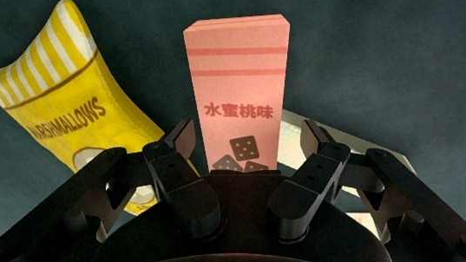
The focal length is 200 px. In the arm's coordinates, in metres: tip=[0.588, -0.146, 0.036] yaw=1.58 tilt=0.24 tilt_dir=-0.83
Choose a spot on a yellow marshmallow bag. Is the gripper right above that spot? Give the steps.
Yellow marshmallow bag: pixel (65, 56)
Spot straight below the gripper: (251, 118)
Error right in the image ≈ -0.154 m
Error up in the image ≈ 0.043 m
Image right, in the arm's axes = (cos(yaw), sin(yaw)) = (cos(1.58), sin(1.58)) = (-0.009, 1.000)
Image up, in the arm's axes = (-sin(yaw), cos(yaw)) = (-1.000, -0.009)
Move = error right · image right + error up · image up = -0.154 · (-0.009, 1.000) + 0.043 · (-1.000, -0.009) = (-0.042, -0.154) m
Target = tip + move = (0.588, -0.146) + (-0.042, -0.154) = (0.546, -0.300) m
Length of the move = √((-0.042)² + (-0.154)²) = 0.160 m
Lined up (within 0.02 m)? 0.160 ≥ 0.02, so no
